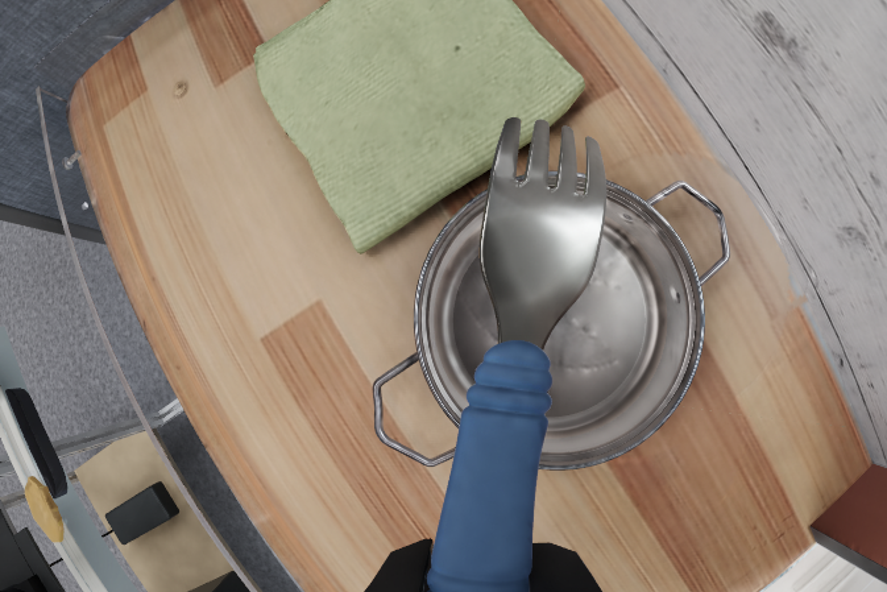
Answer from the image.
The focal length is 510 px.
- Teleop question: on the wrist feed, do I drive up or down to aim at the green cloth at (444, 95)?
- I'd say up.
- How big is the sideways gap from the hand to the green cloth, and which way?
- 1.7 centimetres to the left, roughly.
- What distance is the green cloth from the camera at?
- Looks like 18.7 centimetres.
